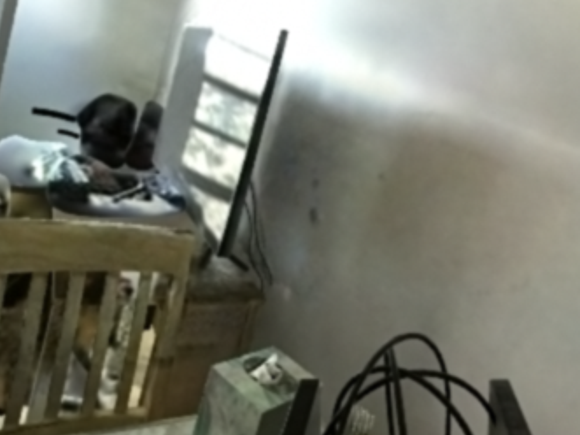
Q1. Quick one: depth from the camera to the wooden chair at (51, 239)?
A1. 1.044 m

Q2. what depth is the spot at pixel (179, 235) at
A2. 1.153 m

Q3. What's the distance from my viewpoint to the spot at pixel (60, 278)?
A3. 1.248 m

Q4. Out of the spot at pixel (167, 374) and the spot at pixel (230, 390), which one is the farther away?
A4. the spot at pixel (167, 374)

